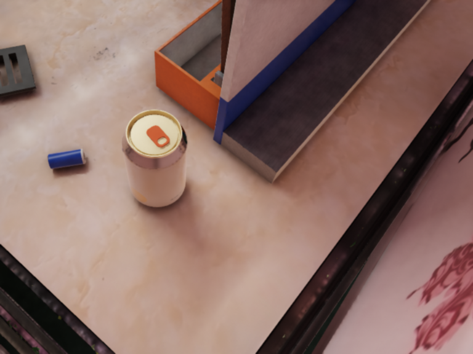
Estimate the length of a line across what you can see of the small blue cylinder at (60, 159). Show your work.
True span ≈ 4.2 cm
Opposite edges: (48, 161), (84, 156)
Apparent span = √((84 - 48)² + (161 - 156)²) = 36 px
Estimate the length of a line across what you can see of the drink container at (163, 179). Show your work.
True span ≈ 6.2 cm
Opposite edges: (123, 158), (186, 158)
Apparent span = 186 - 123 = 63 px
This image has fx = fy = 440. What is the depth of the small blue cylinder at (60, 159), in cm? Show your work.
Depth = focal length · true span / apparent span = 440 · 4.2 / 36 = 51.3 cm
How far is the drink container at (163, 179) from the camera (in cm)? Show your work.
Depth = focal length · true span / apparent span = 440 · 6.2 / 63 = 43.3 cm
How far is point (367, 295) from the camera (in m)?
0.509
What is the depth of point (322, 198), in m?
0.556
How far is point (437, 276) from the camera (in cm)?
38.3
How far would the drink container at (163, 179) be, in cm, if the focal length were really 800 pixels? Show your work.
Depth = focal length · true span / apparent span = 800 · 6.2 / 63 = 78.7 cm
